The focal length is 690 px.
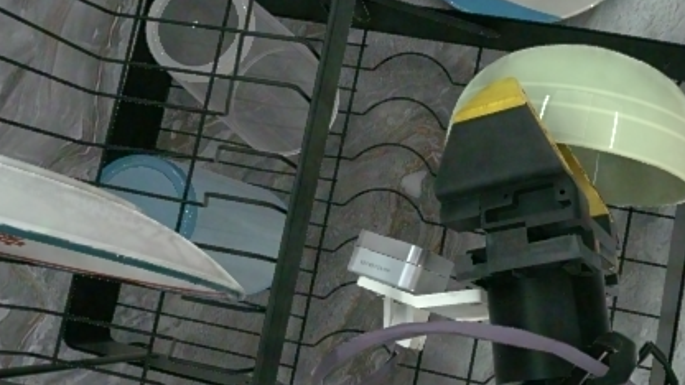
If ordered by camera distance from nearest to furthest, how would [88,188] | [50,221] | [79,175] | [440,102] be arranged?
[50,221] < [88,188] < [440,102] < [79,175]

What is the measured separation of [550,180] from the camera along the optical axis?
0.285m

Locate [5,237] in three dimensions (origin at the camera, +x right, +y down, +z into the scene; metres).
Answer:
(-0.155, 0.022, 0.351)

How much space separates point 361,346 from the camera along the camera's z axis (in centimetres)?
29.9

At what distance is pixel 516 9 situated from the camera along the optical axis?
0.526 metres

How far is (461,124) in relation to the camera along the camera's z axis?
310 mm

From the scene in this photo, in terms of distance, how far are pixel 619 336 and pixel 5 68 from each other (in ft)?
1.902

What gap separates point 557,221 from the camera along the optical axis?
0.275 metres

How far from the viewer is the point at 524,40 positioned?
1.583ft

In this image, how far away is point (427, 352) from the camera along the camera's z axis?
0.506m

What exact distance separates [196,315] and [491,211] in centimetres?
33.0

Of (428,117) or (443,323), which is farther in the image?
(428,117)

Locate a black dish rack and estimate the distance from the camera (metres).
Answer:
[132, 139], 0.545 metres

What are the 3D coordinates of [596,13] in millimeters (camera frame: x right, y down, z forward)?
(195, -137, 517)

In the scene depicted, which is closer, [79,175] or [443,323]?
[443,323]

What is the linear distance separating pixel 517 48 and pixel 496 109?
0.709 feet

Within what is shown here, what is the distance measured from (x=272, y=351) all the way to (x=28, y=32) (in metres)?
0.478

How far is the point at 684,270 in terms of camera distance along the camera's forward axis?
0.400 m
